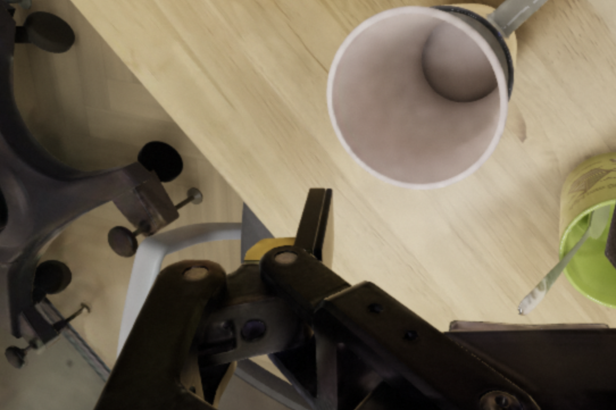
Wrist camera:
Prompt: Approach-axis distance from fingertips to the spoon, please. Use millimeters.
Response: 115 millimetres

Prompt: How far should you strafe to line up with the spoon? Use millimeters.
Response: right: 74 millimetres

Prompt: How far to go forward till I'm level with the cup at 514,17? Use millimeters.
Response: 164 millimetres

Prompt: is the cup at 514,17 left of the jaws
Response: no

Prompt: Robot, is the surface at 516,217 under 500 millimetres from your finger tips?
Response: yes

Prompt: Quick one: in the hand's frame, is the spoon up or down from the tool line, and how far? Use millimeters.
Response: down: 118 millimetres

